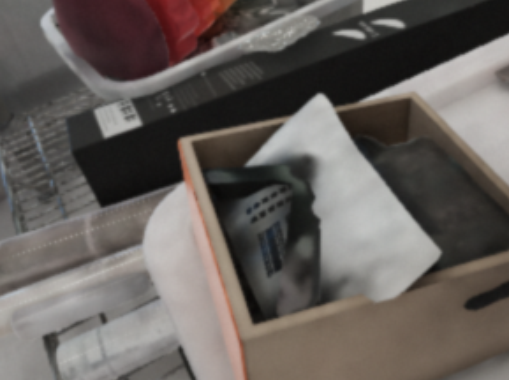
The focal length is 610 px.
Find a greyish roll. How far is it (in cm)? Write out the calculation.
Position in the image: (115, 287)
Endpoints: (53, 276), (70, 323)
Apparent span = √((70 - 53)² + (323 - 276)²) = 50 px
Actual span ≈ 4.3 cm
Depth = focal length × actual span / apparent span = 610 × 4.3 / 50 = 52.5 cm
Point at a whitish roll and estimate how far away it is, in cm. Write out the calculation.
Position in the image: (110, 347)
Endpoints: (104, 324), (127, 372)
Apparent span = √((127 - 104)² + (372 - 324)²) = 53 px
Actual span ≈ 4.0 cm
Depth = focal length × actual span / apparent span = 610 × 4.0 / 53 = 46.0 cm
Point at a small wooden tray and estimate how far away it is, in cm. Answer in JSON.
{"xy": [293, 350], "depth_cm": 21.3}
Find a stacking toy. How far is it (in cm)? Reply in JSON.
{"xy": [118, 18], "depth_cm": 57.5}
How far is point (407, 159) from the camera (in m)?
0.298
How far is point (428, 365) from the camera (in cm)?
25.0
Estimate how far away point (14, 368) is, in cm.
67.5
